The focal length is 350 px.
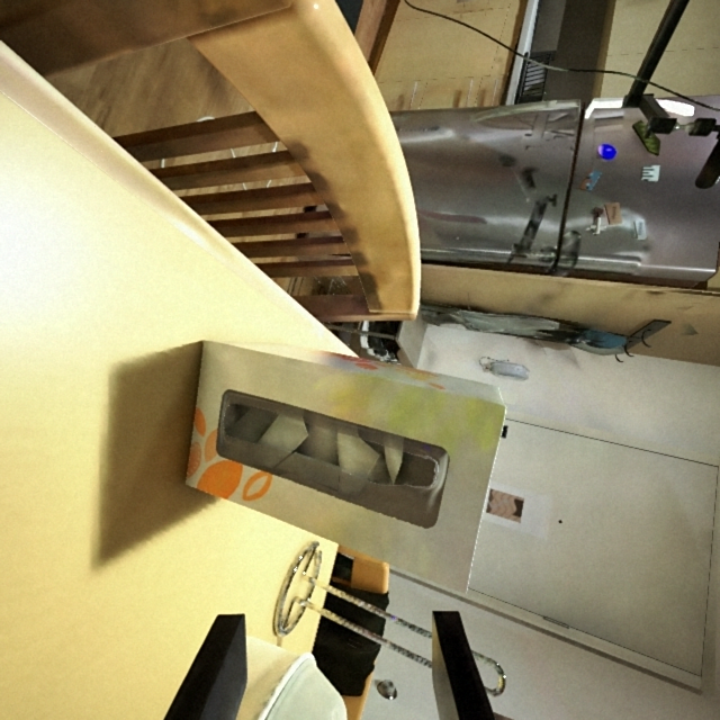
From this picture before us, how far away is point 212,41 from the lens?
0.624 feet

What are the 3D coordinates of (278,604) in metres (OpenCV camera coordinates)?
(-0.116, 0.348, 0.497)

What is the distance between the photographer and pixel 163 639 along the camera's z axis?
0.980ft

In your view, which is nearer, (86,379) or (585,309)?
(86,379)

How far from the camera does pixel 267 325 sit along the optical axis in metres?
0.353

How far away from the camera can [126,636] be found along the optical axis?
261 mm

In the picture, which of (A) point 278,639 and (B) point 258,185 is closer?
(A) point 278,639

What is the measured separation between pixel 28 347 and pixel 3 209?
2.47 inches

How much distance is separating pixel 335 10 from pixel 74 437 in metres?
0.273

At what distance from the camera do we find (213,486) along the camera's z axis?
0.277 metres

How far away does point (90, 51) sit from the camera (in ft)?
0.638

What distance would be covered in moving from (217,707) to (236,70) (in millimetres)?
287

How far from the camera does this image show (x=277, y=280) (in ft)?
5.512

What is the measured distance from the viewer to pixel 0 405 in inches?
6.53

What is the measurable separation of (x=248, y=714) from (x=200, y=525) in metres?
0.178

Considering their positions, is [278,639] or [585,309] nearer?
[278,639]

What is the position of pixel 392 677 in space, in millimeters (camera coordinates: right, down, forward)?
(108, 1069, 1175)
